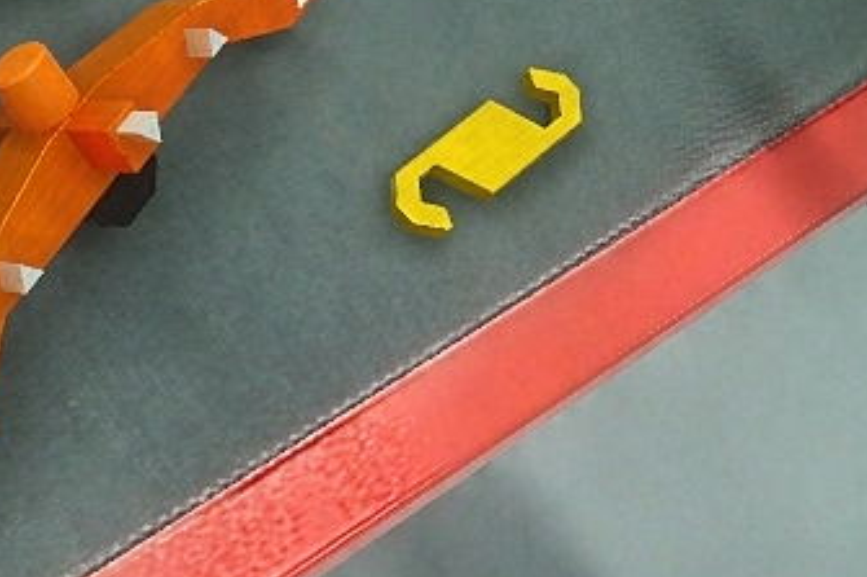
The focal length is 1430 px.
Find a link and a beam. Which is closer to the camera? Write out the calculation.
Link: at (500, 148), depth ≈ 45.0 cm
Beam: at (47, 156), depth ≈ 37.6 cm
Compare the depths: 37.6 < 45.0
Closer: beam
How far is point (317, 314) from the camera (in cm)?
42.4
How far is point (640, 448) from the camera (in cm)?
133.5
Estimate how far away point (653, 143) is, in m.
0.475
